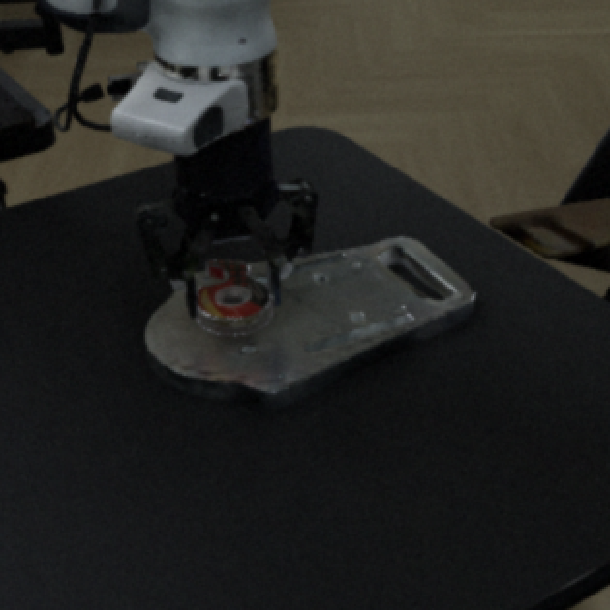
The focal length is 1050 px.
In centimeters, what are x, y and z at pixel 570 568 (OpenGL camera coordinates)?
(17.4, -17.3, -68.7)

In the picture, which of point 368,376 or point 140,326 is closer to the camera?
point 368,376

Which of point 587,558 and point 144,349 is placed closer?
point 587,558

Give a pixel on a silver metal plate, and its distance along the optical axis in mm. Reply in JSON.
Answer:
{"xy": [320, 334], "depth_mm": 877}

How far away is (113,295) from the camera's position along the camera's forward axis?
3.170 ft

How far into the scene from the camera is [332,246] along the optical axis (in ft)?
3.378

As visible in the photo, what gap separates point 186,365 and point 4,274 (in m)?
0.258

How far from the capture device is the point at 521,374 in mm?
857

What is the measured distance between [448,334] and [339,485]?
208mm

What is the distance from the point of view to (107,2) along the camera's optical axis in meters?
0.702

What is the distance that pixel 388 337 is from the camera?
871mm

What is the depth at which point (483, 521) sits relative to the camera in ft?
2.370

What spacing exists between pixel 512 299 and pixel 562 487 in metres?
0.240

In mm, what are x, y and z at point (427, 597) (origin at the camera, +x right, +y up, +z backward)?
(78, -187, -669)

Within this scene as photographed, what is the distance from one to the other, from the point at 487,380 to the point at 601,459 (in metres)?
0.119

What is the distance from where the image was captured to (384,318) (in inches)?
35.21

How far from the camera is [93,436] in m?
0.804

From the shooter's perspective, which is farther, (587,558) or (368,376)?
(368,376)
